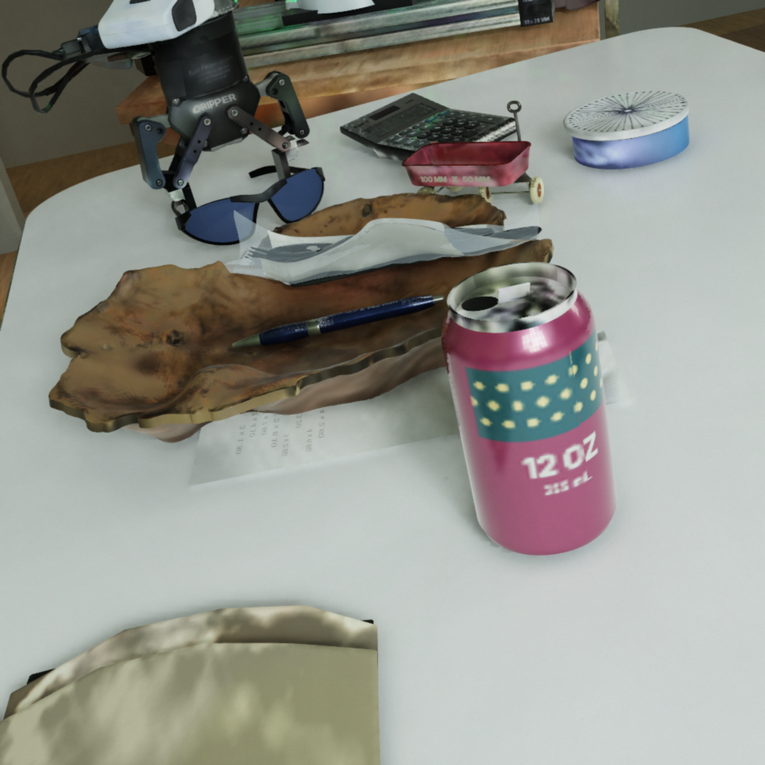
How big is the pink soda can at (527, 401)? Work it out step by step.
Physical size ~ 13.1 cm
Opposite edges: (510, 263), (546, 555)
Size in the image = sqrt((546 - 510)**2 + (555 - 263)**2) = 294 px
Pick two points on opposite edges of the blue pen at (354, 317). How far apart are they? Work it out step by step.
Physical size ~ 14.2 cm
Opposite edges: (232, 346), (444, 297)
Size in the image = sqrt((444 - 232)**2 + (346 - 297)**2) = 218 px
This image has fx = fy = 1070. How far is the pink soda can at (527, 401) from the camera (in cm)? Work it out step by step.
Distance from the camera = focal length * physical size / size in the image = 1070 * 13.1 / 294 = 47.7 cm
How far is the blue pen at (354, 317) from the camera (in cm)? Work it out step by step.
Distance from the camera = focal length * physical size / size in the image = 1070 * 14.2 / 218 = 69.7 cm
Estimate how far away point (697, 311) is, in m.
0.652
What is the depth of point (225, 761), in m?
0.409
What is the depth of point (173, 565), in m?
0.542
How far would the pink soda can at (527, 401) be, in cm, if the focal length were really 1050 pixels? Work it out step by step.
Distance from the camera = focal length * physical size / size in the image = 1050 * 13.1 / 294 = 46.8 cm
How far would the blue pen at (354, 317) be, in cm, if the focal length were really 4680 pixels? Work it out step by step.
Distance from the camera = focal length * physical size / size in the image = 4680 * 14.2 / 218 = 304.8 cm
